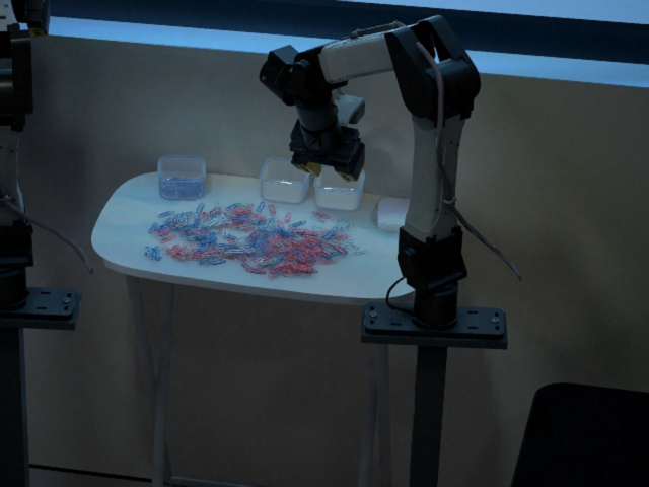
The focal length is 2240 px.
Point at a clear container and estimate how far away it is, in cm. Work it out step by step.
Pixel: (284, 176)
Opposite edges: (258, 177), (309, 183)
Apparent size = sqrt((309 - 258)**2 + (183 - 177)**2) = 51 px
Physical size ~ 8.2 cm
Depth = focal length * physical size / apparent size = 2240 * 8.2 / 51 = 360.2 cm
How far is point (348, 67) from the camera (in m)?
3.151
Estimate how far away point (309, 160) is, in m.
3.348
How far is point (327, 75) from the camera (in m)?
3.184
